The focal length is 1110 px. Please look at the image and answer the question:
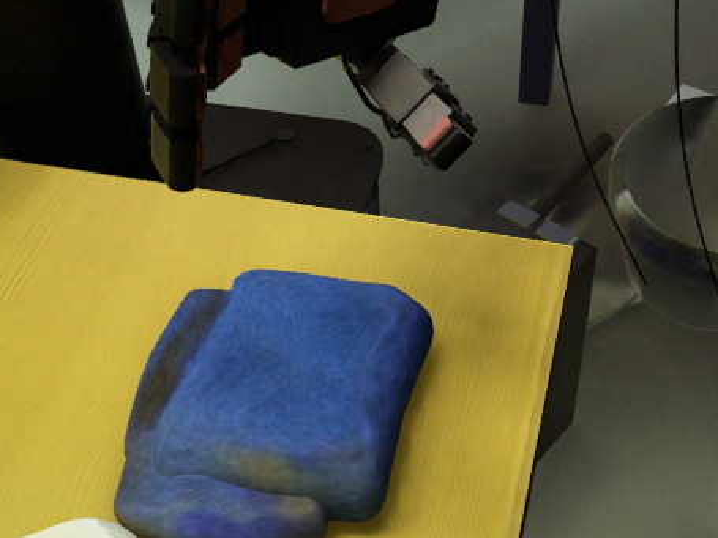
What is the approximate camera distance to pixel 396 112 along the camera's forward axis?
0.698 metres

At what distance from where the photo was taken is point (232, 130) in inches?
61.12

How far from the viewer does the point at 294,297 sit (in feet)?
2.581

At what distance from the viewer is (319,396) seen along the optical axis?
0.730m

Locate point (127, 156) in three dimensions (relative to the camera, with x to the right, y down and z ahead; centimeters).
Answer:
(-24.2, -11.7, 116.3)

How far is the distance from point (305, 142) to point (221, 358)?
80.9cm

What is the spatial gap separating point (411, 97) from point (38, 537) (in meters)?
0.339

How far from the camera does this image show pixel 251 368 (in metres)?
0.746

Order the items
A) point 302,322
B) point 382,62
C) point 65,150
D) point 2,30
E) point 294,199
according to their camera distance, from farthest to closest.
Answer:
point 294,199
point 65,150
point 2,30
point 302,322
point 382,62

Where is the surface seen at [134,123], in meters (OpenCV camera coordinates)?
(-0.233, -0.151, 1.155)

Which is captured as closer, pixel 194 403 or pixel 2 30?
pixel 194 403

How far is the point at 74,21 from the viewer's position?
1.029 metres

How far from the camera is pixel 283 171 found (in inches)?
58.55

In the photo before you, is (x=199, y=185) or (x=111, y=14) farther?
(x=199, y=185)

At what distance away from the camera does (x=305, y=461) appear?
27.44 inches

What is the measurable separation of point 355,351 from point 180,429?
0.128 metres

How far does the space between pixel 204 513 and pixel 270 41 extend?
0.981 ft
